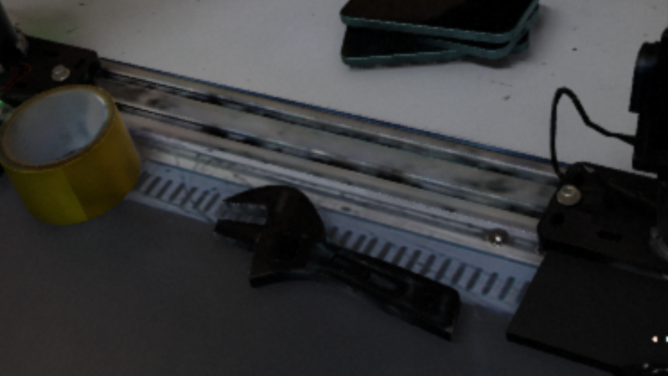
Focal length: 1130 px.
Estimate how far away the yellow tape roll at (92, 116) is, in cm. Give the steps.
True size: about 10.5 cm
Edge pixels: (37, 93), (98, 215)
Size in the image = sqrt((98 - 37)^2 + (215 - 93)^2) = 136 px
Depth = focal length * true size / size in the image = 1130 * 10.5 / 136 = 87.2 cm
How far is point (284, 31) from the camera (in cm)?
93.5
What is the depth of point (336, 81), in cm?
87.5
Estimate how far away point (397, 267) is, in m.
0.710
